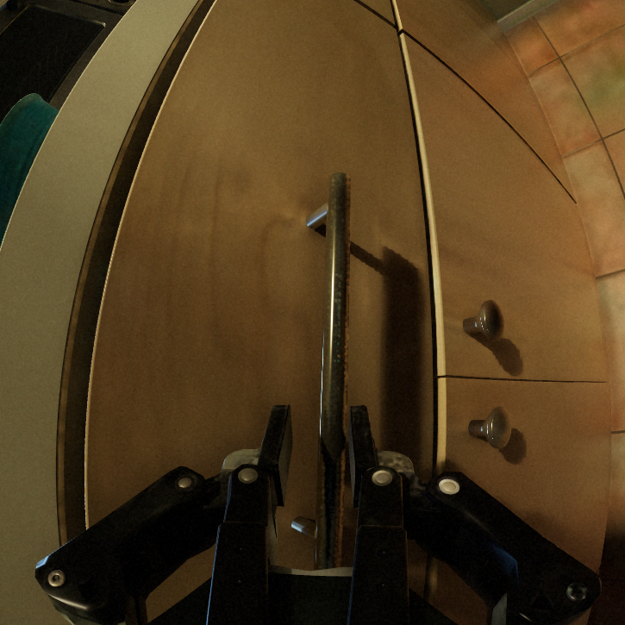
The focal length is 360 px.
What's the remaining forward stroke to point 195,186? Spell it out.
forty-six millimetres
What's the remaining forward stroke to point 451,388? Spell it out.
eighty-three millimetres
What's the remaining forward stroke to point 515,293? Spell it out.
one hundred ninety-three millimetres
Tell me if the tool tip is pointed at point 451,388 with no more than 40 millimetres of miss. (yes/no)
no
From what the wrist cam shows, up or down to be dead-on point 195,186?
up
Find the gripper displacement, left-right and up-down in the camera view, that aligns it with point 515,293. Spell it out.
one hundred ninety millimetres to the right / one millimetre up
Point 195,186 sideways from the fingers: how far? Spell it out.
fifty-nine millimetres to the left
